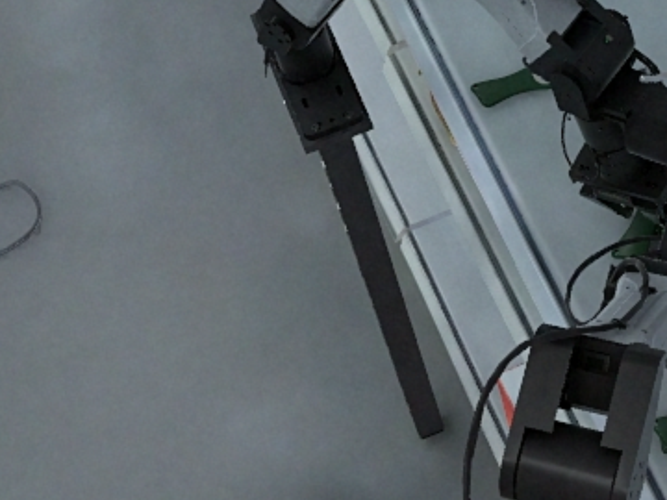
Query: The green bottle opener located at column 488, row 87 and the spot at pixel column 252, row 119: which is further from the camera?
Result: spot at pixel column 252, row 119
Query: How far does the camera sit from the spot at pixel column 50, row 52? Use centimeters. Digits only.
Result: 321
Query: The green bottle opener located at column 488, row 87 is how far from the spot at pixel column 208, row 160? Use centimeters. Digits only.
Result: 124
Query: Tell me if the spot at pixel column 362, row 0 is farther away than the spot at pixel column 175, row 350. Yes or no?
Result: No
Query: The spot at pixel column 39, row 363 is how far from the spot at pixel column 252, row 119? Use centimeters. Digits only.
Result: 59
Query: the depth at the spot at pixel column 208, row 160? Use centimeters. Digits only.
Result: 300
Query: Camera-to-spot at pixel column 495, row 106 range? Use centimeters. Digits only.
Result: 181
